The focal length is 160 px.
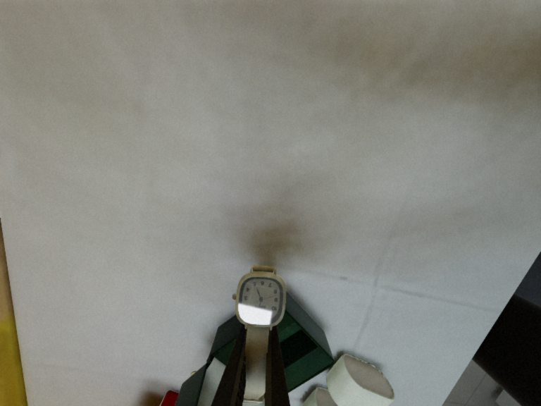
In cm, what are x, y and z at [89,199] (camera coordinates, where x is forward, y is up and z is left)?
(18.3, 0.4, 20.2)

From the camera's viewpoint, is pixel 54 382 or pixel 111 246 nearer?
pixel 111 246

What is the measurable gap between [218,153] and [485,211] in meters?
0.315

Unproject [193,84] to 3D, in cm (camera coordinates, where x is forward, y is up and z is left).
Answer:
(16.0, 11.5, 7.5)

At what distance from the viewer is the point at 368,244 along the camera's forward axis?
199 millimetres

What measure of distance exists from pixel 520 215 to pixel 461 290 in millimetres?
112

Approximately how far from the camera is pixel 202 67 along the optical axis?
0.157 metres

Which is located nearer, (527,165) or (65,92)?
(65,92)

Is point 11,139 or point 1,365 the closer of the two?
point 11,139

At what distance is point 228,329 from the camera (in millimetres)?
197

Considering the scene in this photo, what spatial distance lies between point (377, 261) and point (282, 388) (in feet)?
0.584

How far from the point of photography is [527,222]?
0.197 meters

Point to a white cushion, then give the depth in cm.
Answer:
[358, 383], 20.2 cm

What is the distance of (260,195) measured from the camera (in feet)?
0.606

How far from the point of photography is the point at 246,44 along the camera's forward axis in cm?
15.4

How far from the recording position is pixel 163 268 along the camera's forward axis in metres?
0.202

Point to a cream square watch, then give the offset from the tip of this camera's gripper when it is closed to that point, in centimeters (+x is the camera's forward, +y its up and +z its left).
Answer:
(268, 311), offset (-2.2, 3.7, -0.8)

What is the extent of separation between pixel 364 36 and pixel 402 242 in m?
0.222

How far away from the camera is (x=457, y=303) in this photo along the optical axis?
220mm
